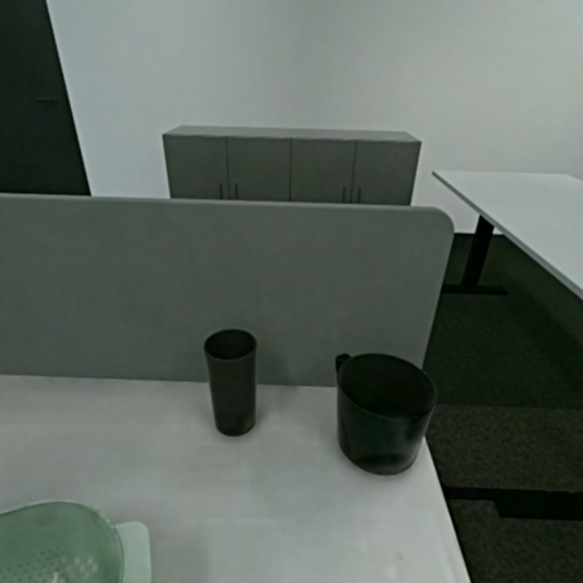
Determine whether pixel column 331, row 400 or pixel column 559, row 496 is closer to the camera.
Pixel column 331, row 400
Which is the far one, pixel column 158, row 449 or pixel column 26, row 534?
Pixel column 158, row 449
What's the camera depth reading for pixel column 248, row 577?
Around 421 mm
If I'm looking through this camera, how far away is pixel column 284, row 294?
Around 586 mm
Looking at this photo, what's the depth of pixel column 89, row 291?
Around 593 mm
Tell me the distance between pixel column 26, row 534 and pixel column 284, row 294.
Around 401 mm
